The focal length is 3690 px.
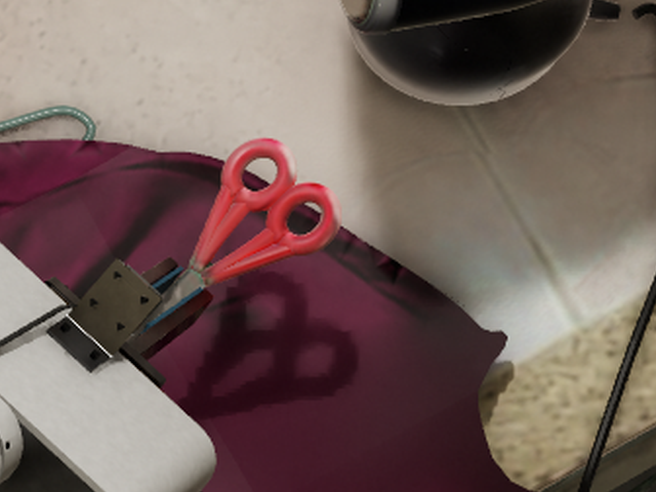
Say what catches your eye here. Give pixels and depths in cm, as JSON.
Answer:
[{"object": "red handled scissors", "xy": [272, 149], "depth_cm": 174.7}]

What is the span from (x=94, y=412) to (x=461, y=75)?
345mm

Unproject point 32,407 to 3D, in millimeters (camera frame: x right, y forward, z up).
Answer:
(-126, 1570, -68)

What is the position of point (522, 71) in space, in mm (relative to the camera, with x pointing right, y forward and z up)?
(97, 1845, 87)

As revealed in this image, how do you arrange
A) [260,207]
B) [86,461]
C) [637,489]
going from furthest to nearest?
[637,489] → [260,207] → [86,461]

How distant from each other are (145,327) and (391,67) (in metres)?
0.248

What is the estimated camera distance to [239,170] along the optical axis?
1.746 m

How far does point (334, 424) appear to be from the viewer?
1.855 metres

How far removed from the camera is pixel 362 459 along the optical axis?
1.850 metres

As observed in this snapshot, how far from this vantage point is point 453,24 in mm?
1830

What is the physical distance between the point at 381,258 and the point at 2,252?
0.300 meters

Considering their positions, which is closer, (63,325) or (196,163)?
(63,325)

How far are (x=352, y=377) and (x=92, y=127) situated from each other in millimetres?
190

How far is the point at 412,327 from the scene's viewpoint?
187.9cm

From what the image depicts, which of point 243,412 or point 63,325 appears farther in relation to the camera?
point 243,412

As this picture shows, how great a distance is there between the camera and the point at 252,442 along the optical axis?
1.842m

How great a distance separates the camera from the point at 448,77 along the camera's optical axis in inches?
72.99

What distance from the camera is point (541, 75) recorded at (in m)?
1.891
